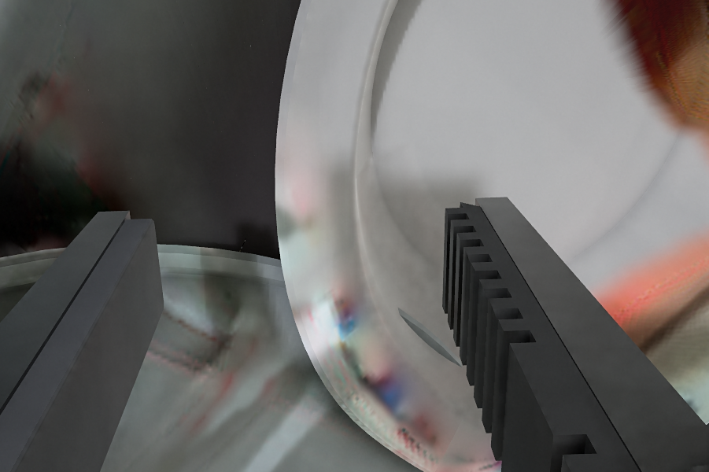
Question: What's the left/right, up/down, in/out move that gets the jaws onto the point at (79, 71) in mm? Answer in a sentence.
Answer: I can touch the point at (79, 71) with my fingertips by moving 42 millimetres left, 11 millimetres up and 64 millimetres forward.

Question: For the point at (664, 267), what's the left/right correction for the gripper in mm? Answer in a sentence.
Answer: I need to move sideways to line up with the point at (664, 267), and the move is 93 millimetres right.

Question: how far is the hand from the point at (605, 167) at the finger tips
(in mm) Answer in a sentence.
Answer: The Euclidean distance from the gripper fingertips to the point at (605, 167) is 141 millimetres.

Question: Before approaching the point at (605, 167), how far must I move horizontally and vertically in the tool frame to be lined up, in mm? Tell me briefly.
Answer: You'd move 77 millimetres right and 21 millimetres down.

